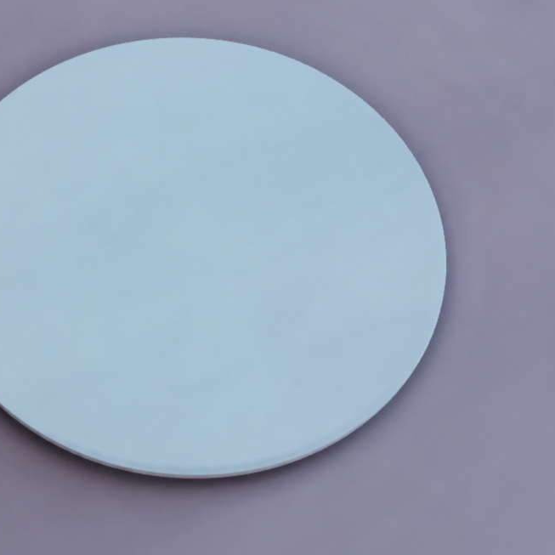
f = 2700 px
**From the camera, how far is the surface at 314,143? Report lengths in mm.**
~477 mm.

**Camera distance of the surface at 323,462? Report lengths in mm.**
~446 mm.

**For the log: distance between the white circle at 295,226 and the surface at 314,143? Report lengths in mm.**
~18 mm.

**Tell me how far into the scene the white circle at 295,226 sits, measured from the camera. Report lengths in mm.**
~467 mm.

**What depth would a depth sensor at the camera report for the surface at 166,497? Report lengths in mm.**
~441 mm.

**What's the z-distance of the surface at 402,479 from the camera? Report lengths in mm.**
~445 mm.

